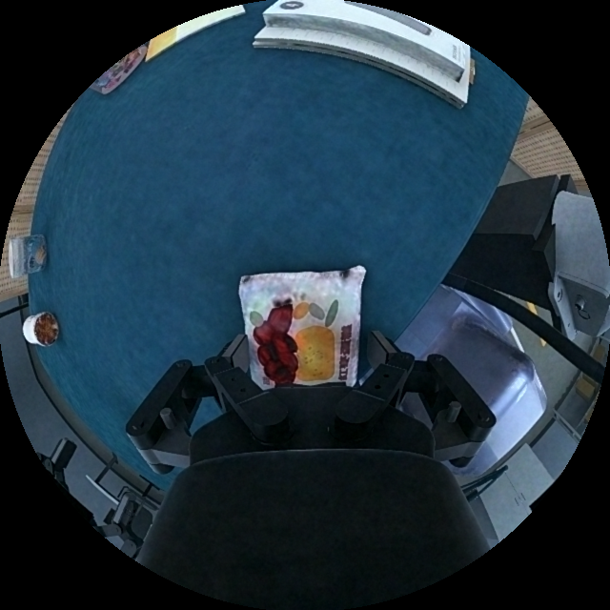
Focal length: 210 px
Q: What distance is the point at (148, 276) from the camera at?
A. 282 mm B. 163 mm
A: B.
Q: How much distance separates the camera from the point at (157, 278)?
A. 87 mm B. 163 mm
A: B.
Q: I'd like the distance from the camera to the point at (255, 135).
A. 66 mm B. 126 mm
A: B.
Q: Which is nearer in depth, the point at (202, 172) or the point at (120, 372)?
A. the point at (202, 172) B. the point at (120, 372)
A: A.
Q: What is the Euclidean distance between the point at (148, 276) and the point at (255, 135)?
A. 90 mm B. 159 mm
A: B.
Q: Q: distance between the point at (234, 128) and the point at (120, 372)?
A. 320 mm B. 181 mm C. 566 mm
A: A.
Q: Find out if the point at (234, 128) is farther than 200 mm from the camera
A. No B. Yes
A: A.
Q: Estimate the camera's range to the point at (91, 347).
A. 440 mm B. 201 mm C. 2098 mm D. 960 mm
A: B.
